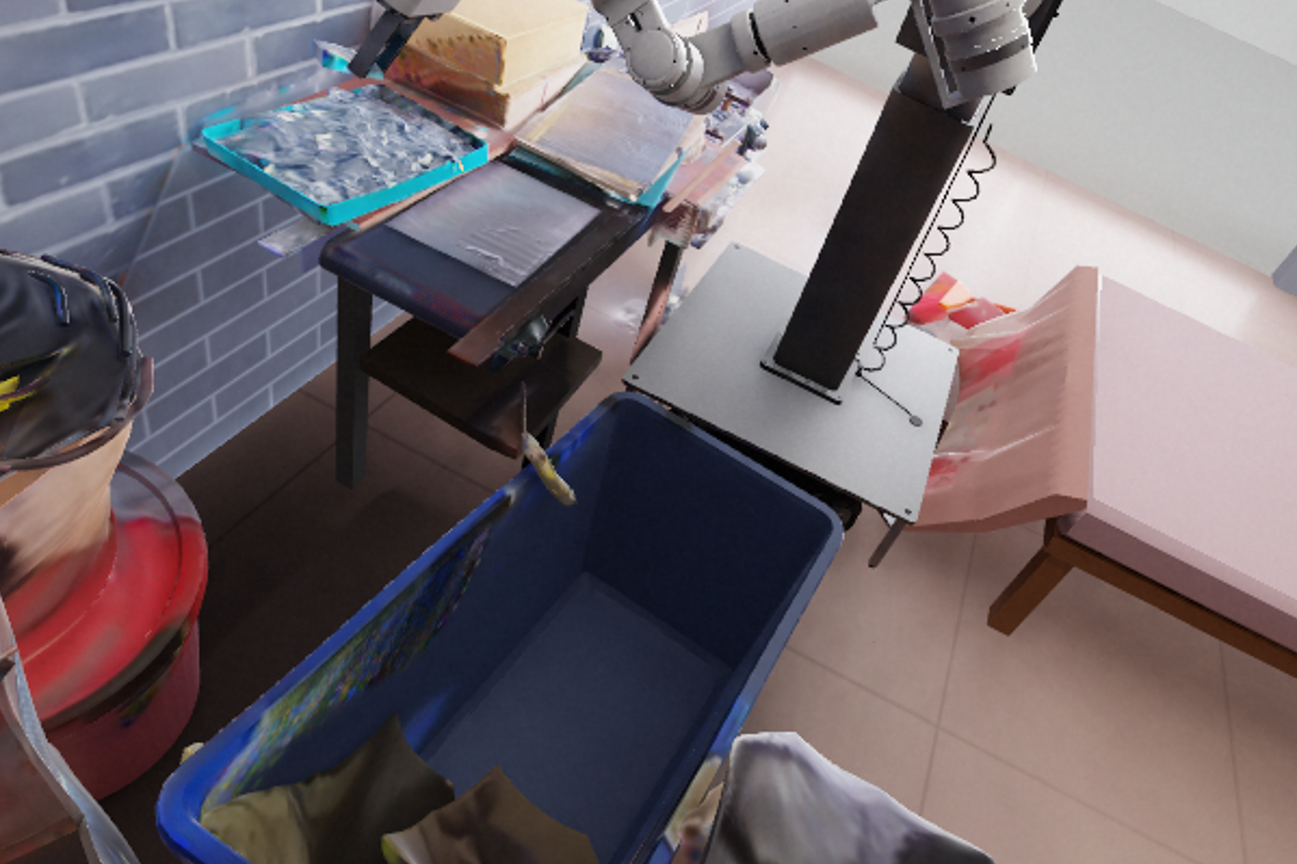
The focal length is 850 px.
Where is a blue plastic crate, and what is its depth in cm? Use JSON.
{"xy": [657, 594], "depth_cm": 143.7}
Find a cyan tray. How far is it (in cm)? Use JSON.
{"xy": [219, 131], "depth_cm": 109.1}
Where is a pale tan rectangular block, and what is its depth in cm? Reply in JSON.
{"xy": [512, 3], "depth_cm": 137.9}
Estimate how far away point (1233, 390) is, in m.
1.936
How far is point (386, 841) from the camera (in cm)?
87.6
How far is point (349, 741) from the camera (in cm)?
96.4
